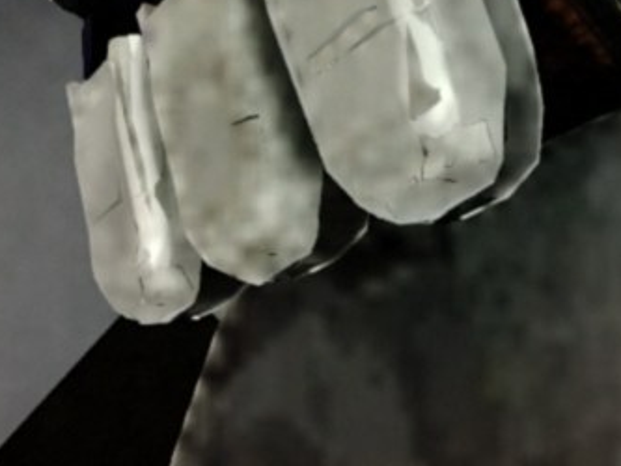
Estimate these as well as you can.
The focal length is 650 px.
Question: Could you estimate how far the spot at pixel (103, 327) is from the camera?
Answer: about 10.3 in

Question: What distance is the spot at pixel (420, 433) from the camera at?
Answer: about 2.7 in

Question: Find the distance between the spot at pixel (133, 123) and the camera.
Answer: about 2.8 in

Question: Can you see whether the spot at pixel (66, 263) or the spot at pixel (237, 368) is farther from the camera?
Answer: the spot at pixel (66, 263)

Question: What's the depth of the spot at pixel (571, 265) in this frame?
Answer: about 2.5 in

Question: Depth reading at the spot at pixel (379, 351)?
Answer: about 3.2 in

